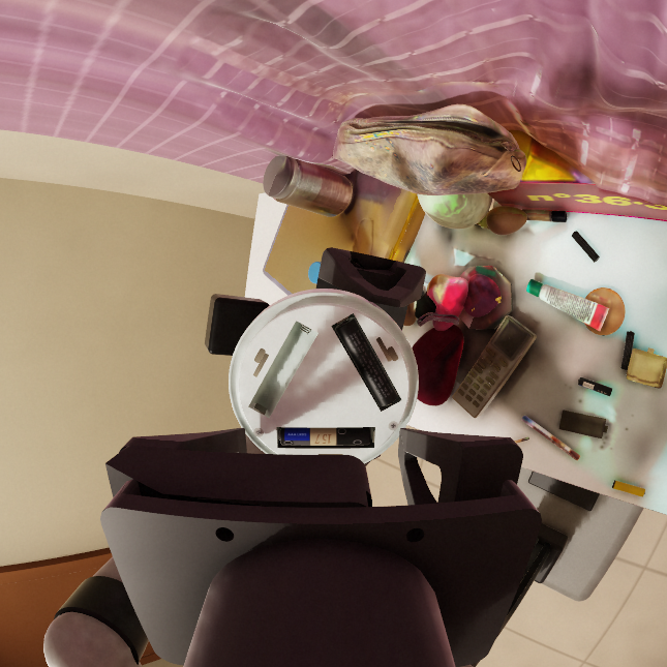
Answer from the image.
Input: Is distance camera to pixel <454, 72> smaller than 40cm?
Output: yes
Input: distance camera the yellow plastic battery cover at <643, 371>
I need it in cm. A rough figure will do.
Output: 35cm
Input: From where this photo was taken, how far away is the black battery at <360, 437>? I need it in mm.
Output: 183mm
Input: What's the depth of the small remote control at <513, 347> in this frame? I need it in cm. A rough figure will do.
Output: 45cm
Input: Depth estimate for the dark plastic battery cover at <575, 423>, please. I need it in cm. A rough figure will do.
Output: 40cm
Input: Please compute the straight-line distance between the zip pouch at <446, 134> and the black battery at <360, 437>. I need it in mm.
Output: 268mm
